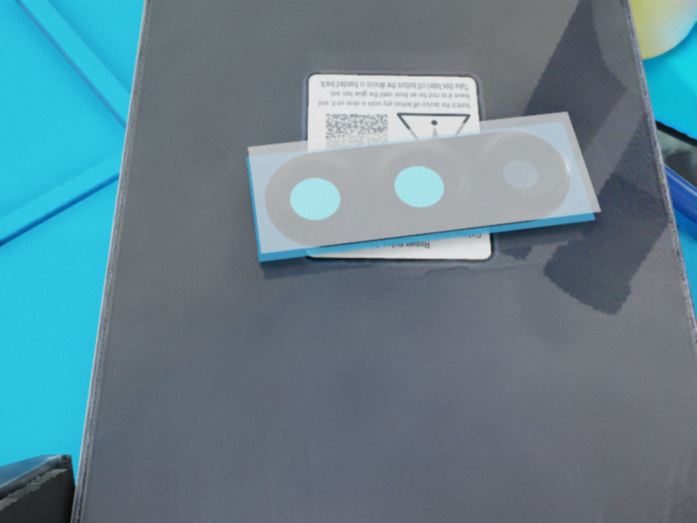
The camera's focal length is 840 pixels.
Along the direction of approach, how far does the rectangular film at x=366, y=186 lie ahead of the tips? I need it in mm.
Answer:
Along the tool axis, the rectangular film at x=366, y=186 sits beyond the tool tip by 19 mm.
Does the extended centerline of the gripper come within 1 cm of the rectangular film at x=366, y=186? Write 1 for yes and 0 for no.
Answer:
0
